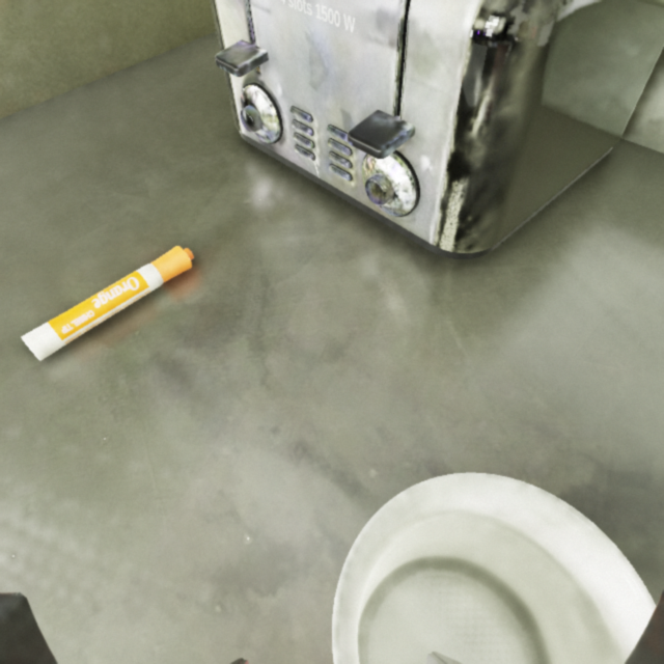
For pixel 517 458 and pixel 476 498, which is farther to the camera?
pixel 517 458

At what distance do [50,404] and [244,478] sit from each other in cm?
13.0

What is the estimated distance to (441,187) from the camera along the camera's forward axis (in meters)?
0.312

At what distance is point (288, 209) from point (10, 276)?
0.698 feet

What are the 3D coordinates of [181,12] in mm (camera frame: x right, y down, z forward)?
(-179, -378, 583)

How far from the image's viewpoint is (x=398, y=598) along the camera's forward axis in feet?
0.713

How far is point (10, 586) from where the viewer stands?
0.760ft

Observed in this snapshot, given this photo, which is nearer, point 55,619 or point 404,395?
point 55,619

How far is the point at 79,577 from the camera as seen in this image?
233 millimetres

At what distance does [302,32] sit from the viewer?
12.65 inches

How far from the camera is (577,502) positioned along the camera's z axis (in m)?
0.249

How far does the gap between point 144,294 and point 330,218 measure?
153 mm

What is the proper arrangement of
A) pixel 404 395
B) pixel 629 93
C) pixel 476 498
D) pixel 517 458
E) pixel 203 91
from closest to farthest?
pixel 476 498 → pixel 517 458 → pixel 404 395 → pixel 629 93 → pixel 203 91

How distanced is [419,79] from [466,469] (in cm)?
21.7

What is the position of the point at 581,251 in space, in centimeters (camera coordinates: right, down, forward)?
(18.3, -5.9, 36.1)

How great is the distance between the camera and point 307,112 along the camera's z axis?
0.365 m

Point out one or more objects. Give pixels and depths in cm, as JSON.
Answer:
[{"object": "orange marker", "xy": [101, 304], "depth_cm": 31.9}]

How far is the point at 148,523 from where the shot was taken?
248 mm
